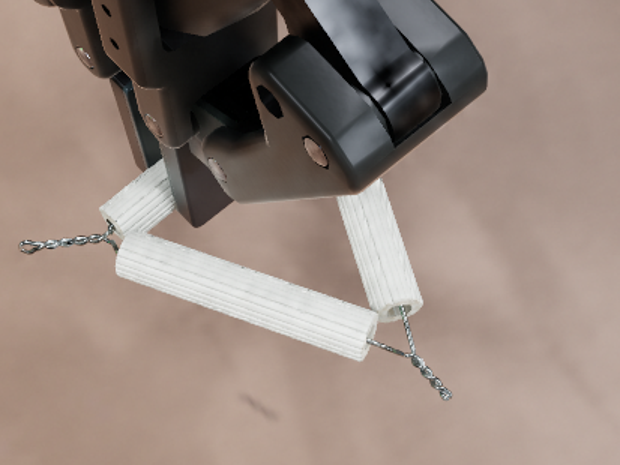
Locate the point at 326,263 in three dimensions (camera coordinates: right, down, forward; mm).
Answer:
(4, 8, 320)

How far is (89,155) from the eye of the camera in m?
0.337

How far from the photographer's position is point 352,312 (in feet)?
0.825

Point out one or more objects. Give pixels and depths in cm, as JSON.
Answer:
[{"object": "white clay triangle", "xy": [242, 288], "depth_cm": 25.4}]

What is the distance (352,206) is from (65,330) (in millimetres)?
90

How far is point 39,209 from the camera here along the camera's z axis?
33.0 centimetres

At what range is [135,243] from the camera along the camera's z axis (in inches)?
10.23

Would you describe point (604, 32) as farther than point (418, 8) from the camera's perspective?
Yes

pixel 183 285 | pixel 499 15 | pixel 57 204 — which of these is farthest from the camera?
pixel 499 15

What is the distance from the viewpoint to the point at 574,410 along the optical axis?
0.300 metres

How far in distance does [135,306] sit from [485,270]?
8.8 centimetres

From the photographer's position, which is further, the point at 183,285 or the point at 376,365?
the point at 376,365

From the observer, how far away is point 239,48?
0.731 ft

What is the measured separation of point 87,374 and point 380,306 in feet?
0.291

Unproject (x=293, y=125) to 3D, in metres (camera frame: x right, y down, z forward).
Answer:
(-0.002, -0.015, 0.178)

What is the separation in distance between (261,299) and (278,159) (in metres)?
0.066

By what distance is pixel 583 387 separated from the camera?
0.991 ft

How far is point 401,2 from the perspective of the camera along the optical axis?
180mm
